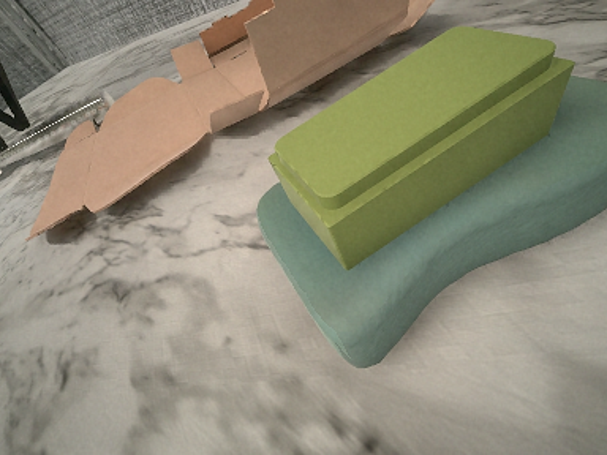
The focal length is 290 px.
**Question:** What's the straight distance from the small green block seen at (324, 169) over to the silver metal garden trowel seen at (49, 130)?
**Answer:** 39.1 centimetres

**Question:** How far does the small green block seen at (324, 169) lie from the point of view of this shot?
**Answer:** 6.2 centimetres

**Question:** Measure the unfolded cardboard box seen at (176, 120) to point (40, 275), straight line.
**Answer:** 14.5 centimetres

**Question:** Looking at this photo, what's the depth of the unfolded cardboard box seen at (176, 120)?
**Answer:** 23.7 centimetres

**Question:** Is the camera closer to the silver metal garden trowel seen at (49, 130) than to point (378, 379)?
**Answer:** no

